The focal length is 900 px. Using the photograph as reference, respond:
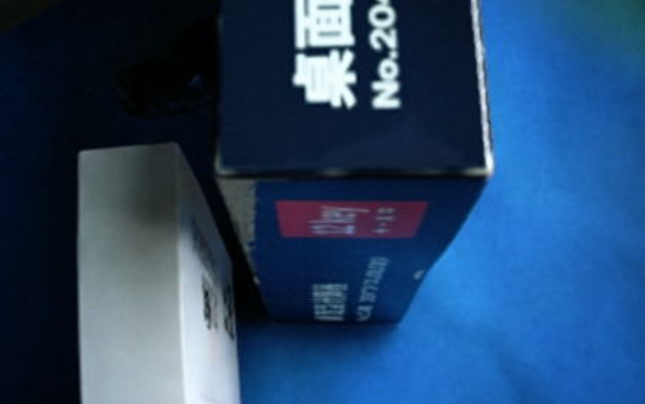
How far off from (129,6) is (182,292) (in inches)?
5.85

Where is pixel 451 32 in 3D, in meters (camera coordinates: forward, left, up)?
(0.118, -0.017, 0.022)

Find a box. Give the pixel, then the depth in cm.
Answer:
(297, 113), 11.5 cm

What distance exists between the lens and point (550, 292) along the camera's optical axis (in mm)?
246

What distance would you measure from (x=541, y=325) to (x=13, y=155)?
6.13 inches

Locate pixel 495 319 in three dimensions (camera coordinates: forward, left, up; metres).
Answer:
(0.244, -0.047, -0.032)

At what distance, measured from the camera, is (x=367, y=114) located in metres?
0.115

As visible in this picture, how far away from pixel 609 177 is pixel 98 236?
161mm

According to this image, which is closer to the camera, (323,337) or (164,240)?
(164,240)

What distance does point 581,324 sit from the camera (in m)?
0.244

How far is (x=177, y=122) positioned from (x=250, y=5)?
144mm

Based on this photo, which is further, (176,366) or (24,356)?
(24,356)

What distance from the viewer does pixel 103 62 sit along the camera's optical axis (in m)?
0.265

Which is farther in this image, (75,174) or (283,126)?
(75,174)

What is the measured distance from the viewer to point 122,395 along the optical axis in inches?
5.55

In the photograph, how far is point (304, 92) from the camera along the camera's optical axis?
11.6 centimetres

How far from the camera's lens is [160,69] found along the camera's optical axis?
26.5 cm

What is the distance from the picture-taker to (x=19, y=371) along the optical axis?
24.1cm
